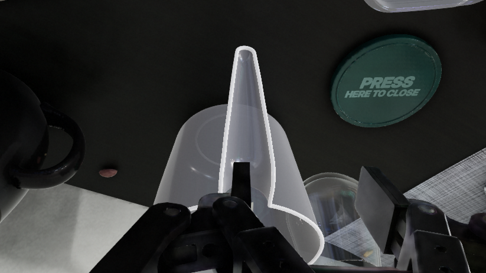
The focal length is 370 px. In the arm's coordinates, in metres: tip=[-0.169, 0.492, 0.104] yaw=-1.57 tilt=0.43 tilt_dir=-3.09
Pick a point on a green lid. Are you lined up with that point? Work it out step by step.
Green lid: pixel (365, 95)
Going straight down, the gripper lands at: (277, 24)
Offset right in the picture ≈ 0.080 m
Offset up in the picture ≈ -0.055 m
Picture right, in the arm's axes = (cos(yaw), sin(yaw)) = (cos(-1.57), sin(-1.57)) = (0.001, -1.000)
Picture up, in the arm's axes = (-sin(yaw), cos(yaw)) = (1.000, 0.001)
Move = offset right · picture right + offset up · picture up = 0.080 · (0.001, -1.000) + (-0.055) · (1.000, 0.001) = (-0.055, -0.080) m
Target = tip + move = (-0.169, 0.492) + (-0.055, -0.080) = (-0.224, 0.412) m
Length of the move = √((-0.055)² + (-0.080)²) = 0.097 m
Lined up (within 0.02 m)? 0.097 ≥ 0.02, so no
